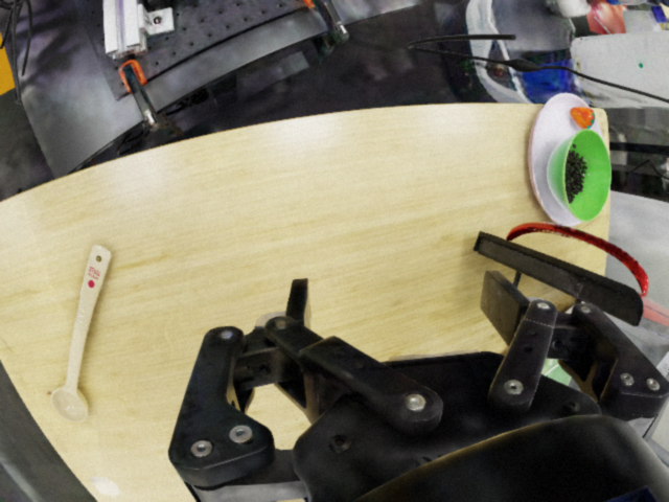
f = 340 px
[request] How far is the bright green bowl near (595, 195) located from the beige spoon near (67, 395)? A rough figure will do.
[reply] 96 centimetres
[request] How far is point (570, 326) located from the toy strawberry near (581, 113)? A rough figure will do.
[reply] 58 centimetres
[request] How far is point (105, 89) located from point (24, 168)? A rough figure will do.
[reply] 107 centimetres
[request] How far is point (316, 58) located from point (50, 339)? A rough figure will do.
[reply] 60 centimetres
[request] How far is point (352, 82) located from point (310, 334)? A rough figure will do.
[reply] 126 centimetres
